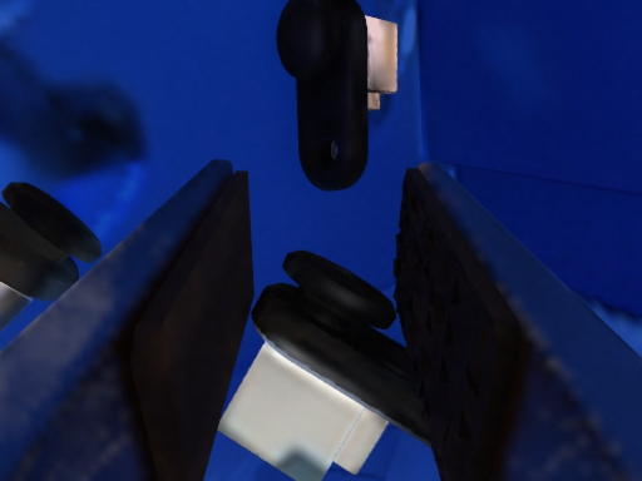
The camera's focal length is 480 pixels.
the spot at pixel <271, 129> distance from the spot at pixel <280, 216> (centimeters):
2.7
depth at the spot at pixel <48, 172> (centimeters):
11.0
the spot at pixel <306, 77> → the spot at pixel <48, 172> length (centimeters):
6.7
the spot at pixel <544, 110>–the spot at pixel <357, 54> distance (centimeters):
5.8
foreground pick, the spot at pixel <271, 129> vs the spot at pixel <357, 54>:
spot at pixel <357, 54>
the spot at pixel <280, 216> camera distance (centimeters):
15.0
